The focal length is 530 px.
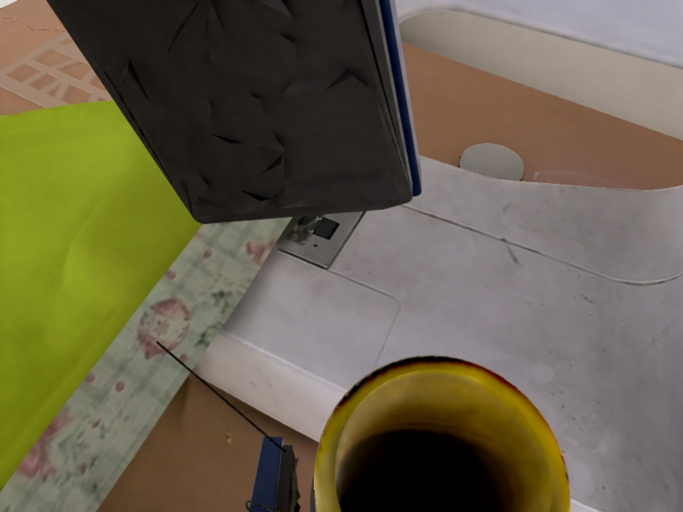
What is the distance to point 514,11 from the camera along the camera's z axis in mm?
103

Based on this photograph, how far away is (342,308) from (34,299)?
0.162 meters

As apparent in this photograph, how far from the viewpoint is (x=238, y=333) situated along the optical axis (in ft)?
0.760

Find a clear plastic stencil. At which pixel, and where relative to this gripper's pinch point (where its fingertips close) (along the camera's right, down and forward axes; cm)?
[56,42], offset (-27.9, -24.9, 39.6)

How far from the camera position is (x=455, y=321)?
0.223 metres

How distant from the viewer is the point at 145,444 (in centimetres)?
27.5

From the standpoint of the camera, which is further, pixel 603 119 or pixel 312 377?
pixel 603 119

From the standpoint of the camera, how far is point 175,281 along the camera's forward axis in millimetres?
238

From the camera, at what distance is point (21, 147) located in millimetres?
303

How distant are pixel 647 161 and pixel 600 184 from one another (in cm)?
5.0

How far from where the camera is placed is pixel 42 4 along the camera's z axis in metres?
0.555

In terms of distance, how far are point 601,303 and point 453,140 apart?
22.5 centimetres

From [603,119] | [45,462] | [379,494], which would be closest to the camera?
[379,494]

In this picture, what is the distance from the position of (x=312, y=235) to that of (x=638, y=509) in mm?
166

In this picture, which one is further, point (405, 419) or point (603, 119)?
point (603, 119)

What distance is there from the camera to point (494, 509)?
75 millimetres

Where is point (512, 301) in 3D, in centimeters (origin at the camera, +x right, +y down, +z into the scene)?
(7.3, 2.0, 22.8)

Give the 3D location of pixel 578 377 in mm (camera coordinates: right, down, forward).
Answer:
(92, 47, 207)
